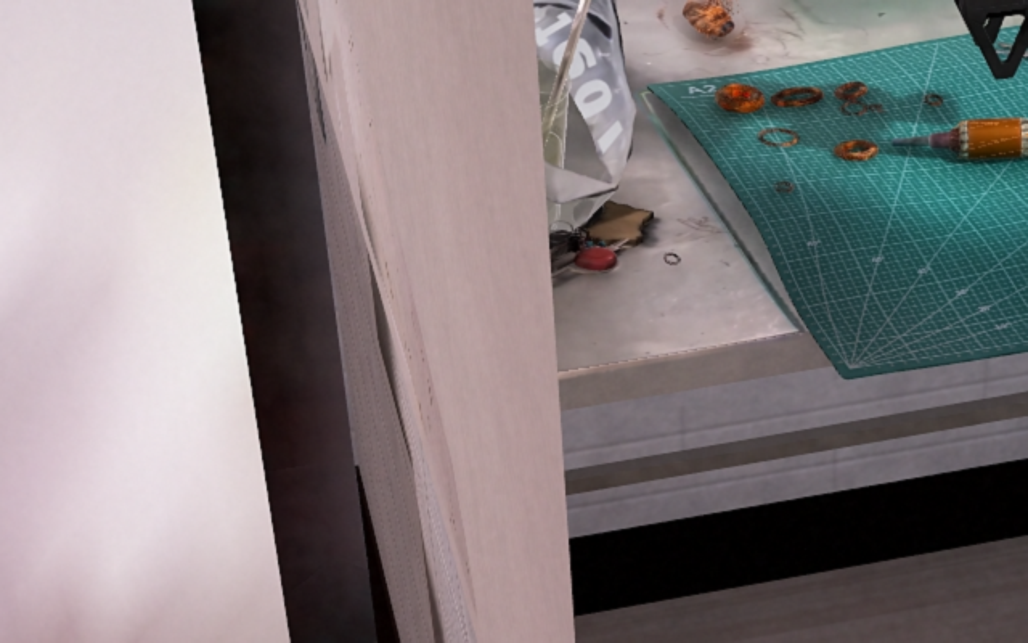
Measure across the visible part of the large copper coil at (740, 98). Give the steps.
Actual size ~ 4.0 cm
Edges: (716, 98), (764, 98)
Size in pixels = 764 - 716 = 48 px
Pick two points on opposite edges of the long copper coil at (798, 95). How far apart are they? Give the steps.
Actual size ~ 4.7 cm
Edges: (769, 99), (823, 93)
Size in pixels = sqrt((823 - 769)**2 + (99 - 93)**2) = 54 px
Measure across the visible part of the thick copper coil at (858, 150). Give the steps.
Actual size ~ 3.6 cm
Edges: (834, 150), (878, 150)
Size in pixels = 878 - 834 = 44 px
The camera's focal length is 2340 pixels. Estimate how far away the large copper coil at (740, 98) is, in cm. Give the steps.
Depth = focal length * actual size / size in pixels = 2340 * 4.0 / 48 = 195.0 cm
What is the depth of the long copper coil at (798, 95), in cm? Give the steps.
Depth = focal length * actual size / size in pixels = 2340 * 4.7 / 54 = 203.7 cm
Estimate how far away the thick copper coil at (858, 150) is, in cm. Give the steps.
Depth = focal length * actual size / size in pixels = 2340 * 3.6 / 44 = 191.5 cm
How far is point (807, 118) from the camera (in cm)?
195.7
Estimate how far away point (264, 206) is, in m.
2.327
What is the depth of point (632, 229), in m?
1.837
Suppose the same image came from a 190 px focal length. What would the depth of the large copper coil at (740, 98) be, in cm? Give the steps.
Depth = focal length * actual size / size in pixels = 190 * 4.0 / 48 = 15.8 cm
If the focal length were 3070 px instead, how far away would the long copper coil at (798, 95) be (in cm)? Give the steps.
Depth = focal length * actual size / size in pixels = 3070 * 4.7 / 54 = 267.2 cm
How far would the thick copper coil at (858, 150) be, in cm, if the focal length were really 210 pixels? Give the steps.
Depth = focal length * actual size / size in pixels = 210 * 3.6 / 44 = 17.2 cm
